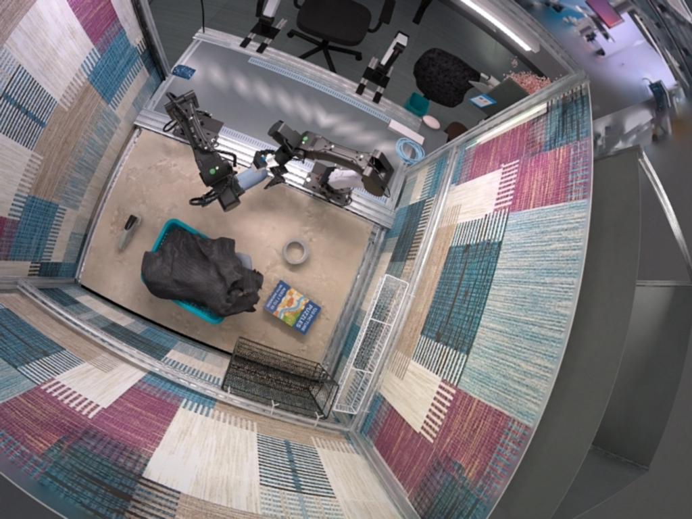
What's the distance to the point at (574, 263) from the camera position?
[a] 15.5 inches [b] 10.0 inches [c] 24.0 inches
[a] 15.5 inches

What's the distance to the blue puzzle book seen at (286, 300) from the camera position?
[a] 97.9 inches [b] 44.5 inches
[b] 44.5 inches

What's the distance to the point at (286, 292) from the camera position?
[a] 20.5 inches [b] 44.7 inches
[b] 44.7 inches

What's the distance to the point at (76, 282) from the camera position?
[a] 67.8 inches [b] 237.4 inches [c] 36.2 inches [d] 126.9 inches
[c] 36.2 inches

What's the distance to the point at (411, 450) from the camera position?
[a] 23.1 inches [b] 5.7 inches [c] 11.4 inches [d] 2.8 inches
[a] 23.1 inches

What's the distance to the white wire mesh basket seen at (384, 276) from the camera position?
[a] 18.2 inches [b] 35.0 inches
[b] 35.0 inches

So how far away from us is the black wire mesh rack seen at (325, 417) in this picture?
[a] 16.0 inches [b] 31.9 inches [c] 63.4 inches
[b] 31.9 inches

